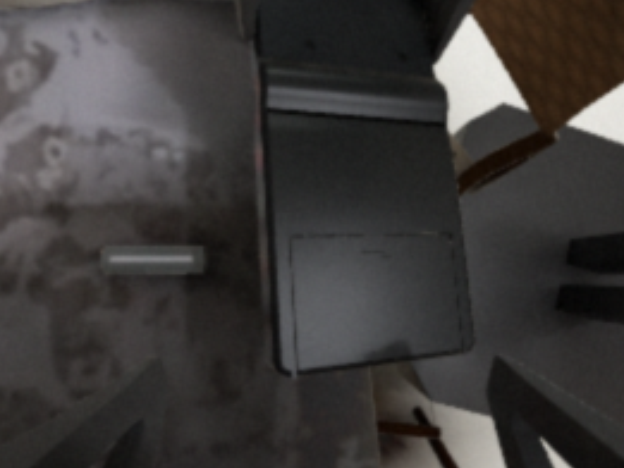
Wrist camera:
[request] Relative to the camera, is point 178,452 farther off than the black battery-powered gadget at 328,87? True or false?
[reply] true
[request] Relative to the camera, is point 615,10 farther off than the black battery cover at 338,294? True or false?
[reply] true
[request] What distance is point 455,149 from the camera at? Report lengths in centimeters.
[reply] 50.8 centimeters or so.
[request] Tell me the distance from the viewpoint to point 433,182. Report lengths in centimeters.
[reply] 15.0 centimeters from the camera.
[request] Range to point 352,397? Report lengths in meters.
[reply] Close to 0.218 meters.
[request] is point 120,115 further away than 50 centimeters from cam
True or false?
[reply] false
